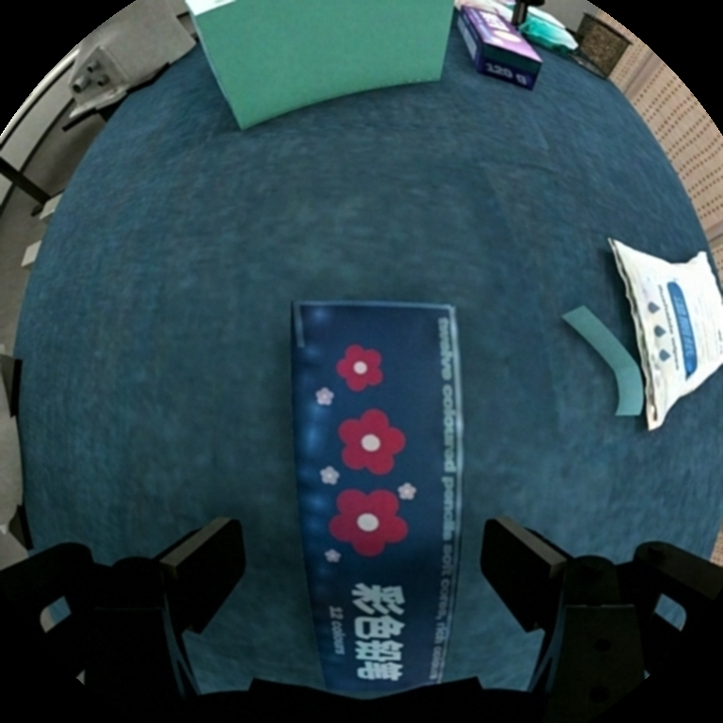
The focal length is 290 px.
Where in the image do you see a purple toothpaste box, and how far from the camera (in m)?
[505, 67], 0.143 m

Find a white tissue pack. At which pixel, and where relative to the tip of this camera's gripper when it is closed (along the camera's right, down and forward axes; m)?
(671, 313), offset (0.191, -0.092, 0.022)

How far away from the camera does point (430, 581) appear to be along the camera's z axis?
7.8 centimetres

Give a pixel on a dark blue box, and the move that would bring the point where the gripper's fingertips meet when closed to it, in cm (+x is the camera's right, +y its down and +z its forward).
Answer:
[345,376], offset (-0.5, -5.8, 0.3)

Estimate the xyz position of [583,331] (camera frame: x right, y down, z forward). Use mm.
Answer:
(116, -15, 122)

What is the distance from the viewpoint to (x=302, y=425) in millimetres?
86

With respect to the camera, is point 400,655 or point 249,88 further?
point 249,88

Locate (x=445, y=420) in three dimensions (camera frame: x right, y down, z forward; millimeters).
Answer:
(26, 18, 86)

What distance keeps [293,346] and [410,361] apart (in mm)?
36

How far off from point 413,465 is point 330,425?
2.8 centimetres

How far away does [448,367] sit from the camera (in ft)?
0.290

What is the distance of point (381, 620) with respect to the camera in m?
0.076

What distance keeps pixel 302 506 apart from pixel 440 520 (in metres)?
0.043

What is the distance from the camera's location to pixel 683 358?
0.104m

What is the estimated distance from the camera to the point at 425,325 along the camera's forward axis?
0.296 ft

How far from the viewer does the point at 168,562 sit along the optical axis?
0.150 ft

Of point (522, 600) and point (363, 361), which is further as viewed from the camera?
point (363, 361)

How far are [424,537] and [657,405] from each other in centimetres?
15.9

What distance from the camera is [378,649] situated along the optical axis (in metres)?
0.073

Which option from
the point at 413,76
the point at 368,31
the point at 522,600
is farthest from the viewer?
the point at 413,76
